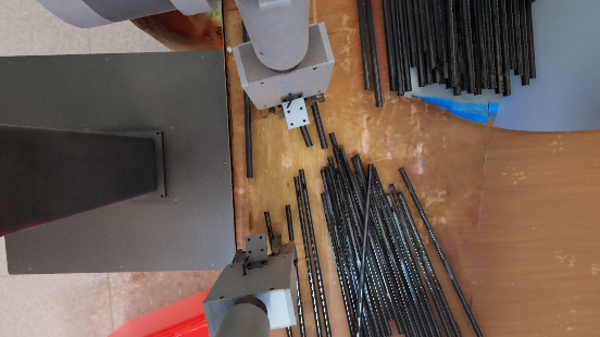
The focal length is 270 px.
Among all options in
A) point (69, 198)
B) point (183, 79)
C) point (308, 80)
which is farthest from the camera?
point (183, 79)

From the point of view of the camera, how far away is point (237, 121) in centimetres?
48.1

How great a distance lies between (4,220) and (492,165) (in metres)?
0.722

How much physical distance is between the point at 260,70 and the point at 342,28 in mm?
284

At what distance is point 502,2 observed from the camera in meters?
0.452

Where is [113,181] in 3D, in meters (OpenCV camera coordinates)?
(-0.362, 0.024, 0.527)

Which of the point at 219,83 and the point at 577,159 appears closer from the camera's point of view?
the point at 577,159

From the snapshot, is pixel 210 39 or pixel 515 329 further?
pixel 210 39

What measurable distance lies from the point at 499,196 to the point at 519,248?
10.3 cm

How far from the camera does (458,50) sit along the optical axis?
0.459 meters

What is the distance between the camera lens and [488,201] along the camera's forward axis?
1.626 ft

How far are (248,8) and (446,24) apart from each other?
0.425 metres

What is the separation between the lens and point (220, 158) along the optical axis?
703mm

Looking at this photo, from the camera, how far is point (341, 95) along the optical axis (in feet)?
1.575

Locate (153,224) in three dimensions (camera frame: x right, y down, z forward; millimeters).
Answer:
(-383, 146, 712)

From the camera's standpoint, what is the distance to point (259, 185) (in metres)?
0.489

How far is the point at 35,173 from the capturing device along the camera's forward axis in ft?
1.208

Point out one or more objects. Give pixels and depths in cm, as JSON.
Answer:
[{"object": "black tube", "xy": [459, 33], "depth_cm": 45.5}, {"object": "heaped thin tube", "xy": [333, 245], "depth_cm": 48.9}]
